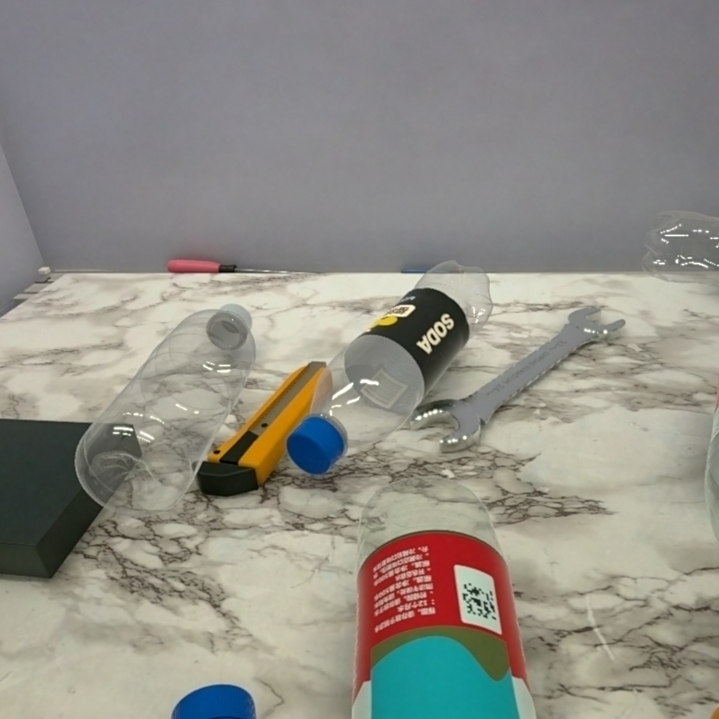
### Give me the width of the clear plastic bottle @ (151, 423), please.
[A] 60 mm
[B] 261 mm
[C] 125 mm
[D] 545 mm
A

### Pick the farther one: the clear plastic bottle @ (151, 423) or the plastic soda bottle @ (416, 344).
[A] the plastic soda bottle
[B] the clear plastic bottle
A

